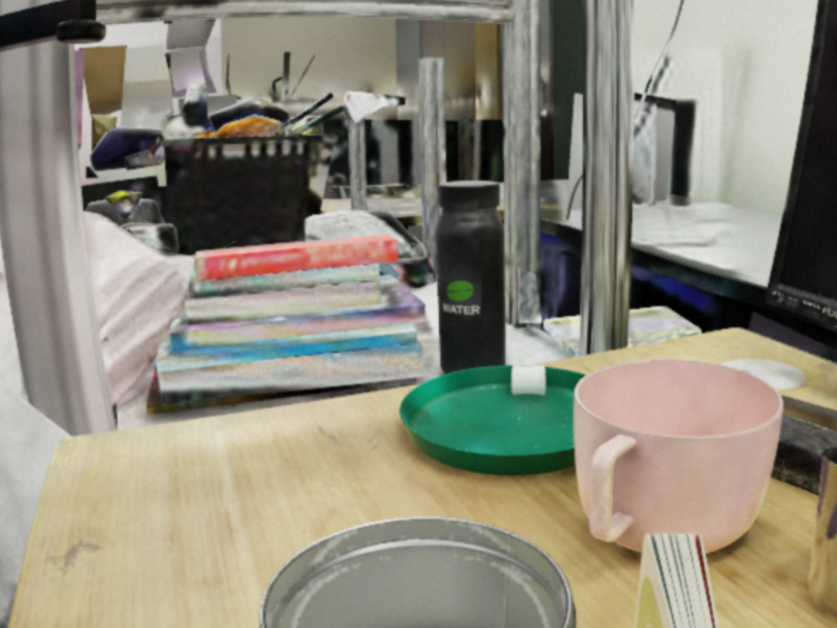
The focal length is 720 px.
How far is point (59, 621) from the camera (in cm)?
31.6
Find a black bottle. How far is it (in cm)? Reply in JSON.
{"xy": [462, 205], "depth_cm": 78.9}
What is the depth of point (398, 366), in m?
0.75
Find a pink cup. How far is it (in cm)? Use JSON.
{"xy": [690, 415], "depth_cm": 48.3}
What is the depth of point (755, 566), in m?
0.39
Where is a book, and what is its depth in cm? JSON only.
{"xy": [408, 311], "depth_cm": 77.8}
